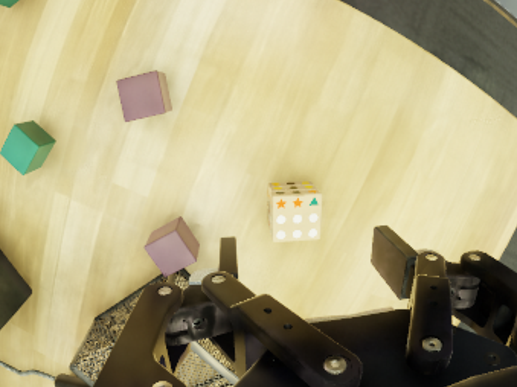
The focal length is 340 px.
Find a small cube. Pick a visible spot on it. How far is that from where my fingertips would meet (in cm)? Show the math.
Where the fingertips would meet: pixel (304, 243), depth ≈ 16.9 cm
Small cube: pixel (296, 223), depth ≈ 20.2 cm
Forward = object depth - fingertip depth = 20.2 - 16.9 = 3.3 cm
Right of the fingertips ≈ 0.1 cm
Down from the fingertips ≈ -0.6 cm
Distance = √(forward² + right² + down²) = √(3.3² + 0.1² + (-0.6)²) = 3.4 cm
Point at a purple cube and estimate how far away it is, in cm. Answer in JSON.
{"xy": [170, 241], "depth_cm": 20.7}
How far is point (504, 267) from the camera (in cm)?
9.9
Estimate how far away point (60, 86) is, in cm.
20.6
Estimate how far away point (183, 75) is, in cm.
20.9
